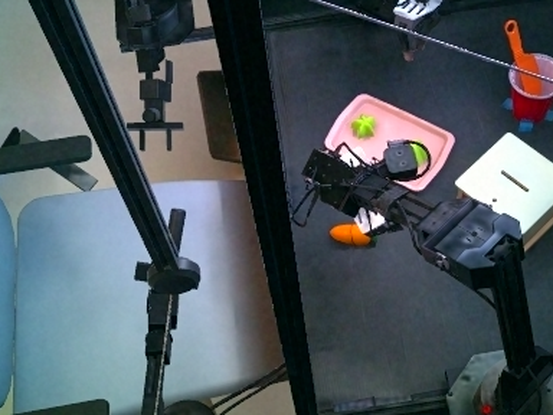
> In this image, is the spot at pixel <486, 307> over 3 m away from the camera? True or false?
False
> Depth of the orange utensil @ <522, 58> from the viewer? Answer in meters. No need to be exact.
1.6
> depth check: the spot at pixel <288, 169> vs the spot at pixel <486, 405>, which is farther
spot at pixel <288, 169>
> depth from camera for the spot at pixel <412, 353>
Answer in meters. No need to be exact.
1.5
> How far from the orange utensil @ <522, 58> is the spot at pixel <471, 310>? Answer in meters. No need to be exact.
0.5
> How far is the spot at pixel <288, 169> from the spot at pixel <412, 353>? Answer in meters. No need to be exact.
0.4
